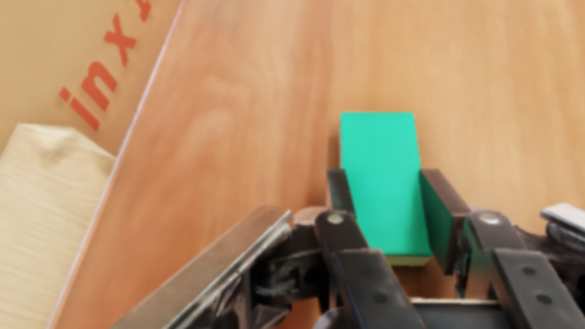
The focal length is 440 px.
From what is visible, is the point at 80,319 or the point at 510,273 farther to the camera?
the point at 80,319

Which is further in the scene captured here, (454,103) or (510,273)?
(454,103)

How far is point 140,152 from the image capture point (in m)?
0.192

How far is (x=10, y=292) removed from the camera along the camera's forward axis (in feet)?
0.502

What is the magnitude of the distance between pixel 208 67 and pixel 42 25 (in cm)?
7.4

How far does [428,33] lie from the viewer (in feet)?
0.720

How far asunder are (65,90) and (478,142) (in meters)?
0.181

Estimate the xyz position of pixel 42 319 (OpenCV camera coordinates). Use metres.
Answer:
(-0.092, 0.057, 0.159)

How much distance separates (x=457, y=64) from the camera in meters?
0.210

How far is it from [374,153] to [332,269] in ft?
0.255

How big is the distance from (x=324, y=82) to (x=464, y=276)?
11.2 cm

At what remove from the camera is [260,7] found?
9.12 inches

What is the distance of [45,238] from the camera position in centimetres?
16.5

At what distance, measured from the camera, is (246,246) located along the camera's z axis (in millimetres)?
105

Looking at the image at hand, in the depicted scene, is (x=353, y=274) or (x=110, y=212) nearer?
(x=353, y=274)

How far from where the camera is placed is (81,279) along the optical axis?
0.544 feet

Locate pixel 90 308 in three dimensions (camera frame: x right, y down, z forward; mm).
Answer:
(-75, 53, 161)
